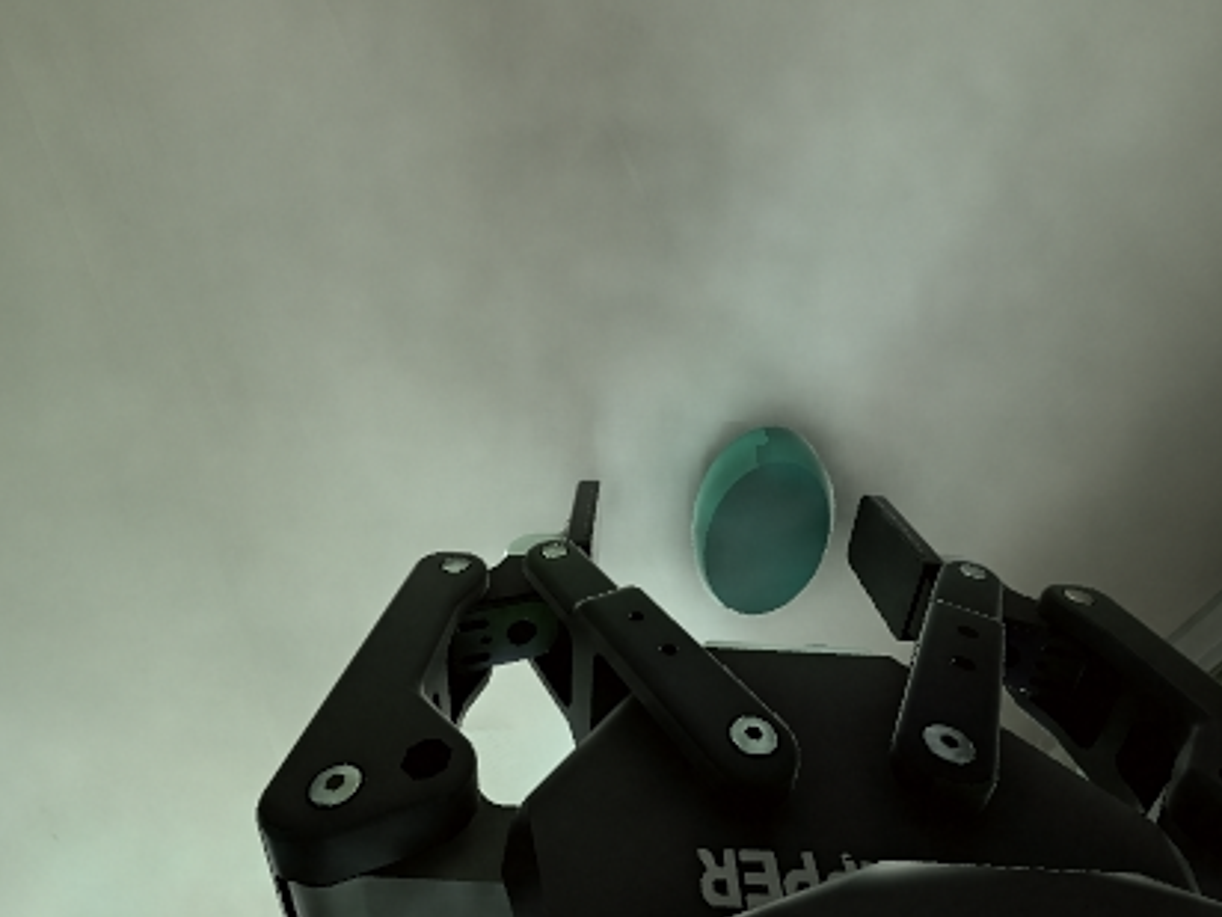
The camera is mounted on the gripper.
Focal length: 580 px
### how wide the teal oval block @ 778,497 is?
3.9cm

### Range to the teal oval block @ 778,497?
16.1cm

